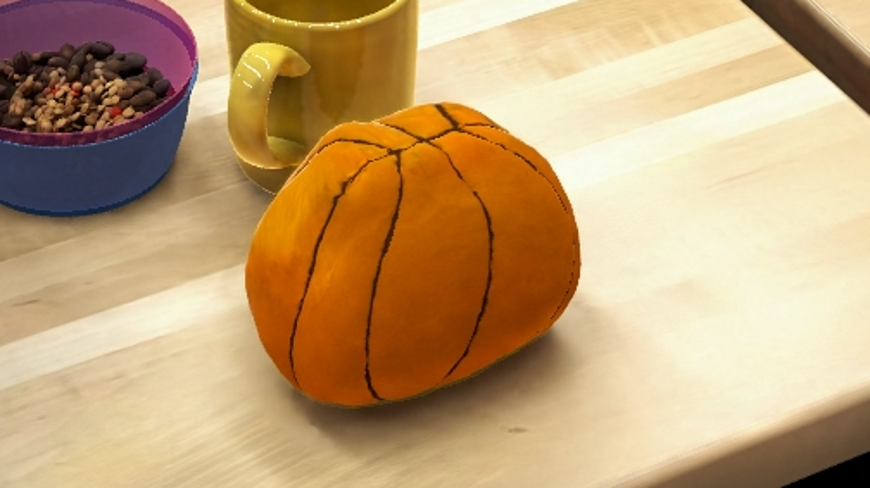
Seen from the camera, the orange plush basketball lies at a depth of 1.32 metres.
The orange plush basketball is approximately 0.14 metres in width.
